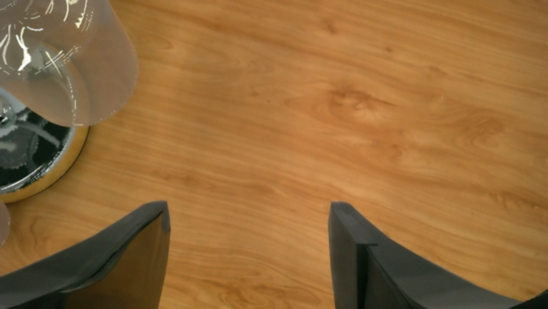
**When you look at this photo, can you tell me which of the two, the spot at pixel 471,175 or the spot at pixel 140,300, is positioned farther away from the camera that took it? Use a full sentence.**
Depth comparison of the spot at pixel 471,175 and the spot at pixel 140,300: the farther is the spot at pixel 471,175.

**Compute the norm of the vector from the spot at pixel 231,46 to the spot at pixel 471,175. Use a full sentence.**
The direct distance between the spot at pixel 231,46 and the spot at pixel 471,175 works out to 24.1cm.

**How much distance lies between the spot at pixel 478,270 and the spot at pixel 140,300, point to point? Use a full sentence.**
The 3D distance between the spot at pixel 478,270 and the spot at pixel 140,300 comes to 37.9cm.

**What's the distance to the spot at pixel 491,97 from the camera position? Use a full sentence.**
The scene depth at the spot at pixel 491,97 is 46.5cm.

**How far from the spot at pixel 422,4 is the spot at pixel 212,104? Use a full sentence.**
The distance separating the spot at pixel 212,104 and the spot at pixel 422,4 is roughly 21.6cm.

**depth from camera for the spot at pixel 422,4
Use a full sentence.**
The estimated depth of the spot at pixel 422,4 from the camera is 48.2cm.

